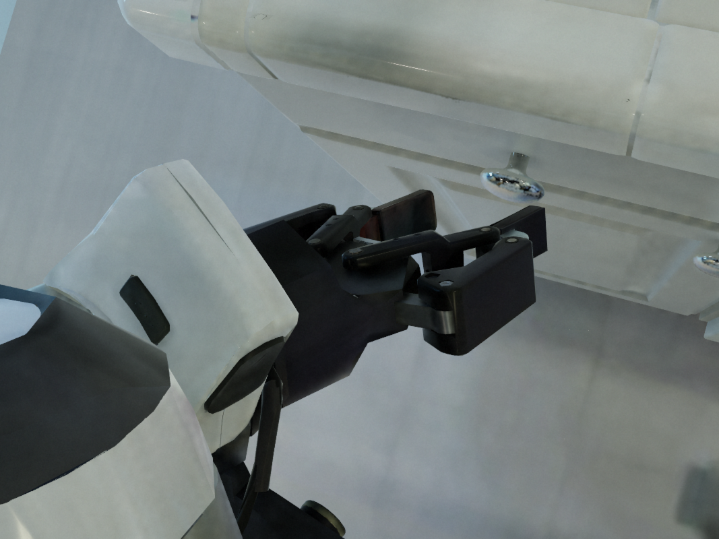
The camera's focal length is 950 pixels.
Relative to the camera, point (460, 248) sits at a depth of 0.39 meters.
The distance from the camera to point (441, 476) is 1.26 meters.
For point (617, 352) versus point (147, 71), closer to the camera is point (617, 352).
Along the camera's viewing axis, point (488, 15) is 0.37 meters out.
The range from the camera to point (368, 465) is 1.28 meters.
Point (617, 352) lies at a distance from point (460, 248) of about 0.89 meters.
